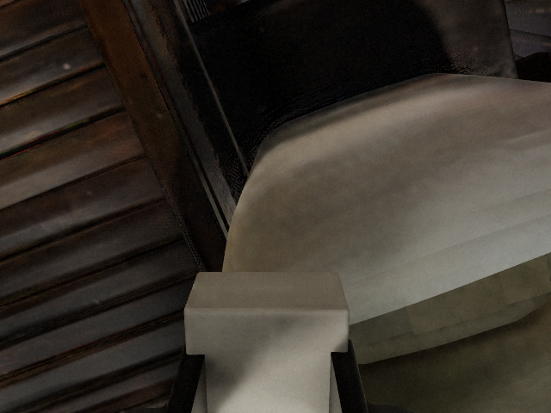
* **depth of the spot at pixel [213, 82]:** 64.8 cm
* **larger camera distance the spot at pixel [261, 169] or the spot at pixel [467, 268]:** The spot at pixel [261, 169]
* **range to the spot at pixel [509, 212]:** 20.6 cm
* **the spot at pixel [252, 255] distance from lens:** 23.7 cm
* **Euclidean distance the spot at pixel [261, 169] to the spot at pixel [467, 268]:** 18.8 cm
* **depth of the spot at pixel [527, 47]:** 66.4 cm
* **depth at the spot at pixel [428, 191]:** 22.0 cm
